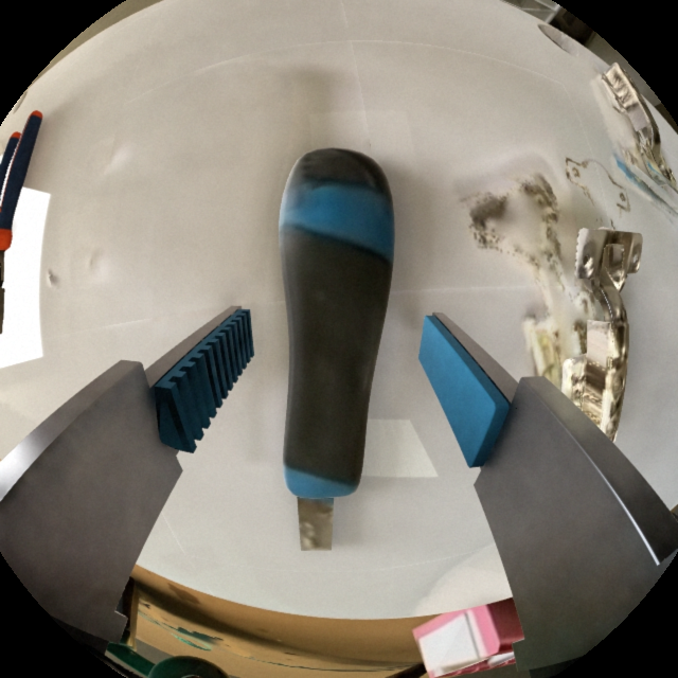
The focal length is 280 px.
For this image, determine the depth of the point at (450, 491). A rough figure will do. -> 12 cm
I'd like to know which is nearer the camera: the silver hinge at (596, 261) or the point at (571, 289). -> the silver hinge at (596, 261)
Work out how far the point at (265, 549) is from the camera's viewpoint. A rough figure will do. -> 12 cm
